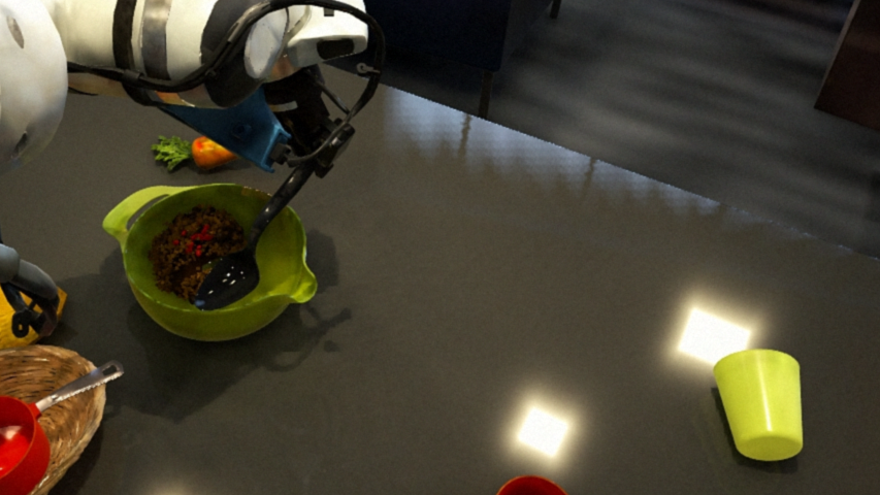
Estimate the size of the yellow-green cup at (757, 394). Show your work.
Physical size ≈ 10.2 cm
Edges: (755, 349), (760, 459)
Apparent size = √((760 - 755)² + (459 - 349)²) = 110 px
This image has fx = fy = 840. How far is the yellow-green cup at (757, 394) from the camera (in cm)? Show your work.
Depth = focal length × physical size / apparent size = 840 × 10.2 / 110 = 77.9 cm
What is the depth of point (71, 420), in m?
0.790
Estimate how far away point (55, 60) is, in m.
0.397
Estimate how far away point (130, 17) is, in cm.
57.1
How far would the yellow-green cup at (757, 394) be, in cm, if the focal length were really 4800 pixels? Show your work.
Depth = focal length × physical size / apparent size = 4800 × 10.2 / 110 = 445.1 cm
